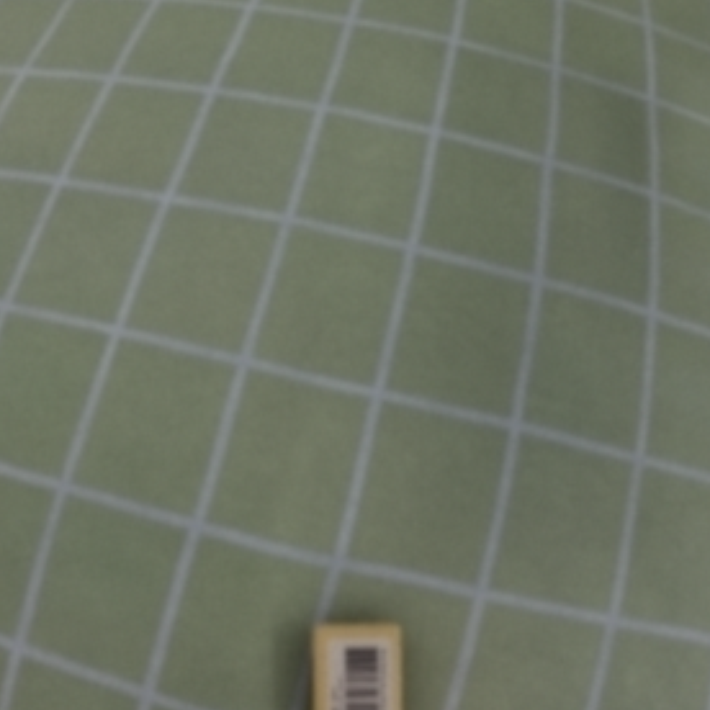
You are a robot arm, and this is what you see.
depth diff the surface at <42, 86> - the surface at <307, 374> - 36 mm.
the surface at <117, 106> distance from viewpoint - 233 mm.
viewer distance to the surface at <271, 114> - 233 mm.
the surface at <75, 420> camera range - 191 mm.
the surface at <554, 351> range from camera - 207 mm.
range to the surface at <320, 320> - 206 mm.
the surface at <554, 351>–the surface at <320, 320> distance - 71 mm.
